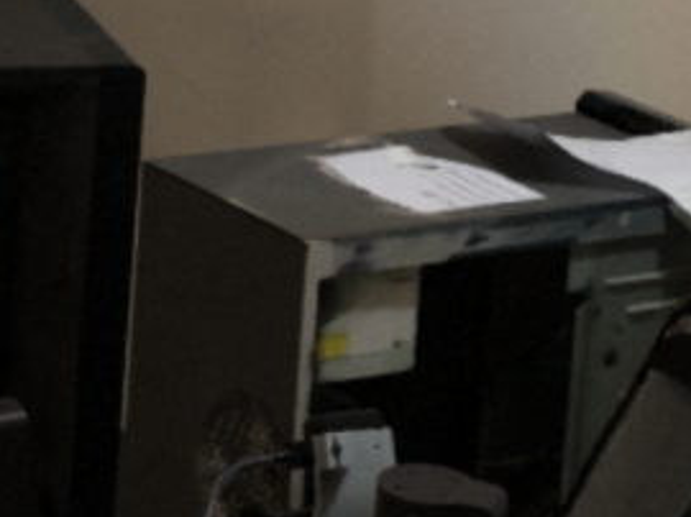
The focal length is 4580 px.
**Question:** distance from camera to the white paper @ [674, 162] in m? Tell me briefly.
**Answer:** The depth is 2.83 meters.

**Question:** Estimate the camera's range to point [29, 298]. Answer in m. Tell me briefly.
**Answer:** Around 3.22 meters.

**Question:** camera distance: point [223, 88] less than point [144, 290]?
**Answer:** No

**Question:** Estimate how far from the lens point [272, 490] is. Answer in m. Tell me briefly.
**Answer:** The camera is 2.69 meters from point [272, 490].

